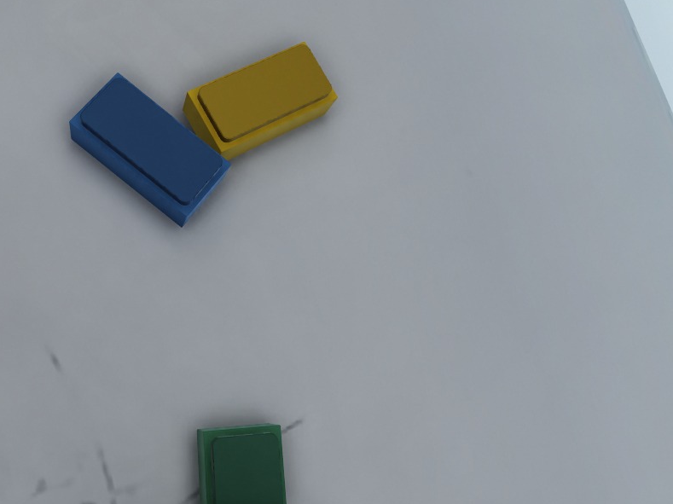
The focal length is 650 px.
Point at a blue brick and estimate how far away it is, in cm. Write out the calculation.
Location: (164, 182)
Edge pixels: (89, 101), (207, 196)
Apparent span = √((207 - 89)² + (196 - 101)²) = 151 px
True span ≈ 6.3 cm
Distance from the camera = focal length · true span / apparent span = 650 · 6.3 / 151 = 27.1 cm
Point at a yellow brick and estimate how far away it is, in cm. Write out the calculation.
Location: (241, 94)
Edge pixels: (194, 132), (323, 71)
Apparent span = √((323 - 194)² + (132 - 71)²) = 143 px
True span ≈ 6.5 cm
Distance from the camera = focal length · true span / apparent span = 650 · 6.5 / 143 = 29.5 cm
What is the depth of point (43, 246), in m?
0.277
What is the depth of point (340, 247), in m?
0.307
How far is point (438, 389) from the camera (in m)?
0.301
